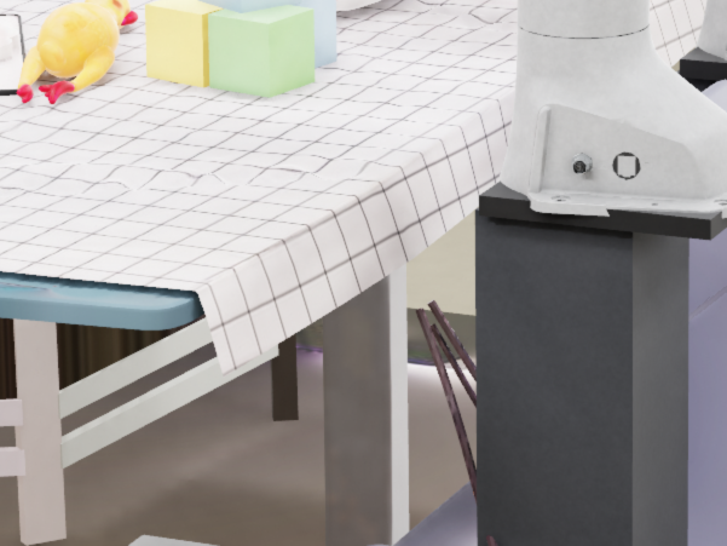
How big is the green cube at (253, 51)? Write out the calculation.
Actual span ≈ 9.8 cm
Endpoints: (209, 52), (314, 50)
Span in pixels = √((314 − 209)² + (52 − 50)²) = 105 px
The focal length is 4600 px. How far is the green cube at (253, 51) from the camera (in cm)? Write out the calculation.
Distance = focal length × actual span / span in pixels = 4600 × 9.8 / 105 = 429.3 cm
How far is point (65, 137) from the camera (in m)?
4.151
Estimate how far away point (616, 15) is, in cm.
381.1
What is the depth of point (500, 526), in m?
3.933
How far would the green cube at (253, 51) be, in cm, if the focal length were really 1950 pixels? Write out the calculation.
Distance = focal length × actual span / span in pixels = 1950 × 9.8 / 105 = 182.0 cm
